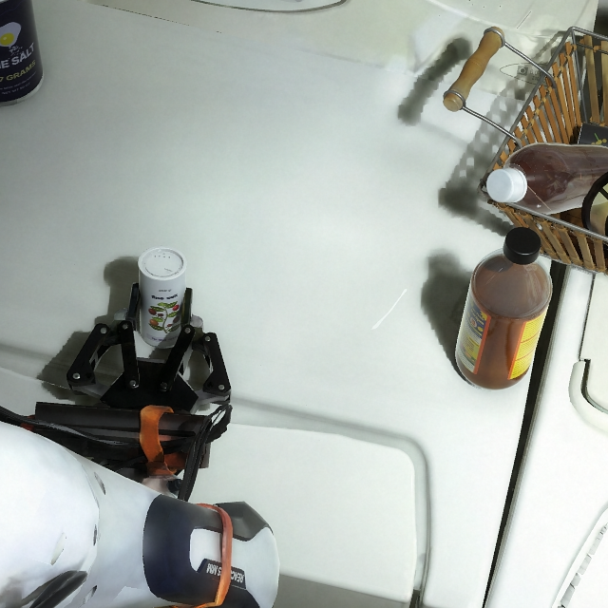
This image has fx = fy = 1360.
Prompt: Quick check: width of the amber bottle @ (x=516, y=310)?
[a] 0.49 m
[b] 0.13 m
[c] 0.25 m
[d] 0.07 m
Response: d

